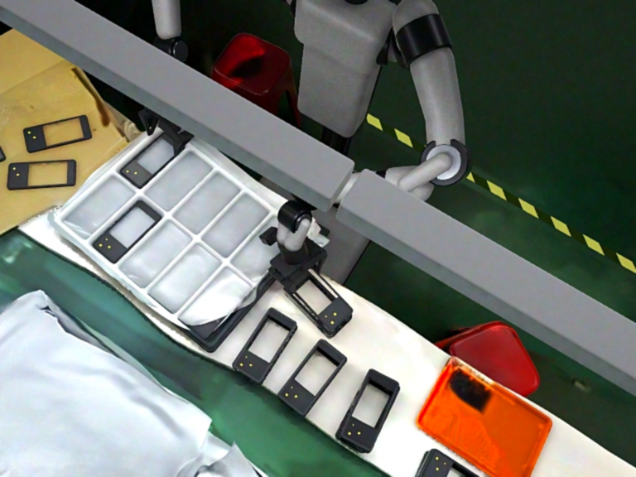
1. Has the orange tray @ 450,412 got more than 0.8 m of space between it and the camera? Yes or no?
yes
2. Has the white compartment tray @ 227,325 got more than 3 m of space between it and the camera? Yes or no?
no
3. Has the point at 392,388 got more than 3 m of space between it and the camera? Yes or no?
no
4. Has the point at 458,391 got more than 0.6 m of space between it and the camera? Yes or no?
yes
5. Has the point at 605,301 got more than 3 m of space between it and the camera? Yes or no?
no
